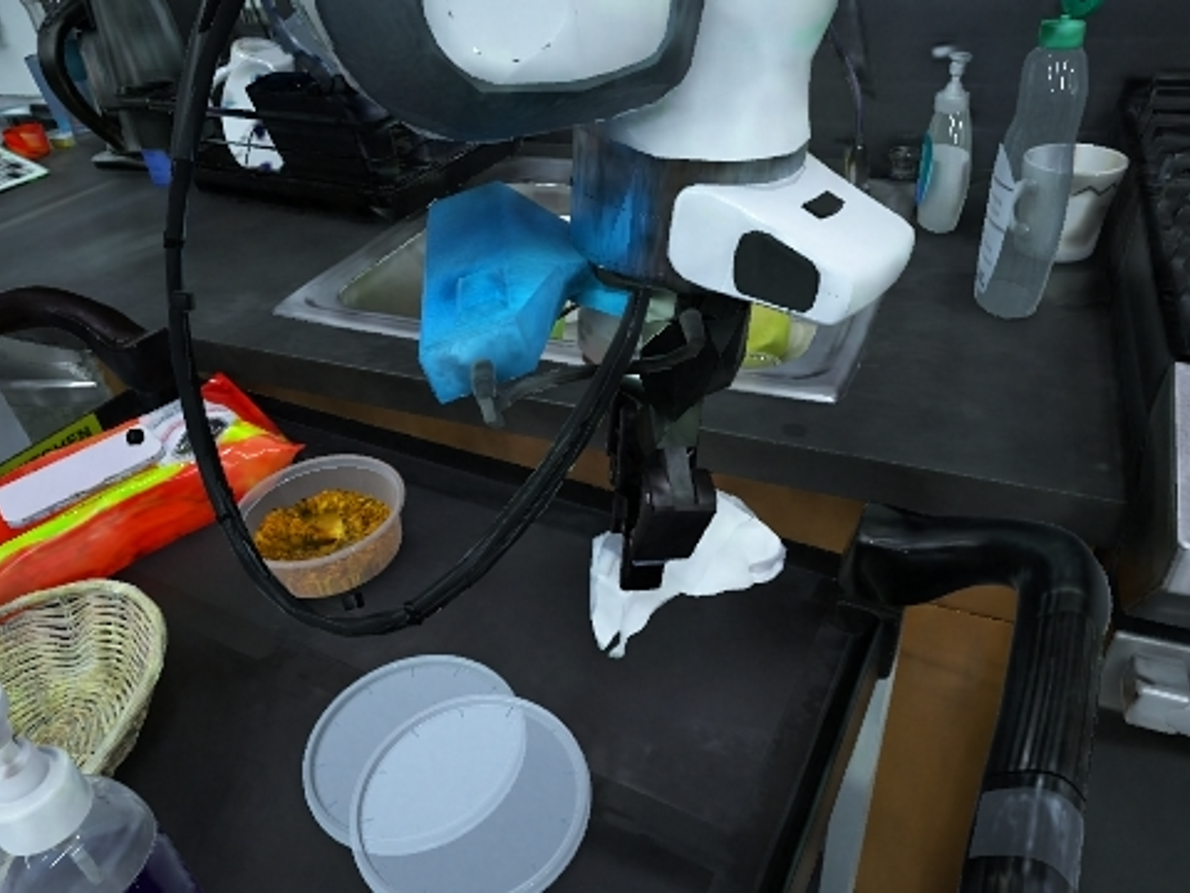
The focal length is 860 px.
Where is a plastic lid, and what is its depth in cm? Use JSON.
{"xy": [487, 812], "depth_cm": 42.1}
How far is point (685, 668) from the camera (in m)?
0.498
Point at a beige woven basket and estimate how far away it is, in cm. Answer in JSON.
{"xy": [83, 670], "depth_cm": 51.1}
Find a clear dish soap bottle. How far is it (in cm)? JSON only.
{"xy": [1027, 239], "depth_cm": 67.4}
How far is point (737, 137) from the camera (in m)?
0.284
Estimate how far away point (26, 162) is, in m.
1.272
